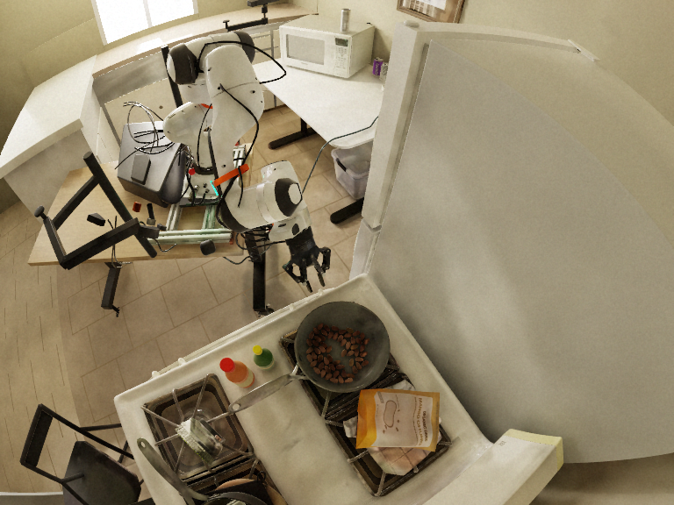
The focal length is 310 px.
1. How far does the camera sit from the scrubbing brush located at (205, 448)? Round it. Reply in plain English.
The z-distance from the camera to the scrubbing brush located at (205, 448) is 0.51 m.
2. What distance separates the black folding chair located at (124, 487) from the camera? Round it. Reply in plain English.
The range from the camera to the black folding chair located at (124, 487) is 0.80 m.
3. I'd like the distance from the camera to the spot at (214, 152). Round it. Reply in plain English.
The camera is separated from the spot at (214, 152) by 0.62 m.
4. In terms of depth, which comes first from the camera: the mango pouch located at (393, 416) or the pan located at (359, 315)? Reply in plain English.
Of the mango pouch located at (393, 416) and the pan located at (359, 315), the one in front from the camera's view is the mango pouch.
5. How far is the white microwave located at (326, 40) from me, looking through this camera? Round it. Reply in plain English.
The white microwave located at (326, 40) has a depth from the camera of 1.60 m.
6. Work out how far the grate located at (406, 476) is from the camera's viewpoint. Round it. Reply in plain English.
The camera sees the grate located at (406, 476) at a depth of 0.56 m.
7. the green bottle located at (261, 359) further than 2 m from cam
no
